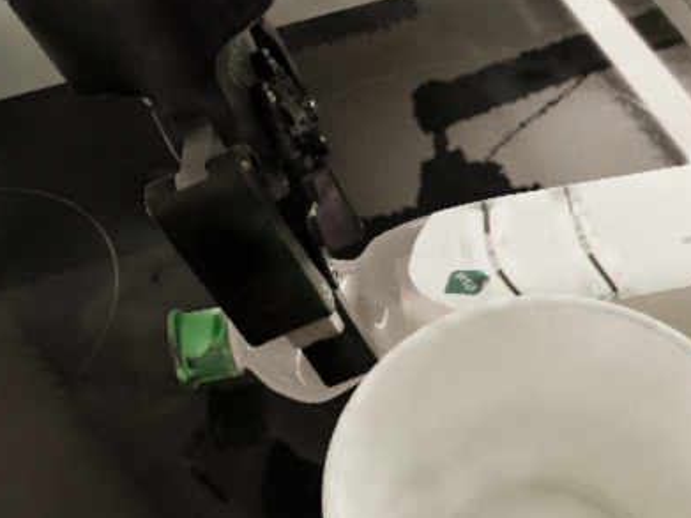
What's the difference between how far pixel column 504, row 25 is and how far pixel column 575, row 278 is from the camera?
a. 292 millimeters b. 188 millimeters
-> b
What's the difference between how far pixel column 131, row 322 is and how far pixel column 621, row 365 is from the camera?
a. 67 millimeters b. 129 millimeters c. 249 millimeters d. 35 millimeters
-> b
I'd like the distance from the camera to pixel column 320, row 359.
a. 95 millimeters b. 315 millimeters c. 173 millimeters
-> b
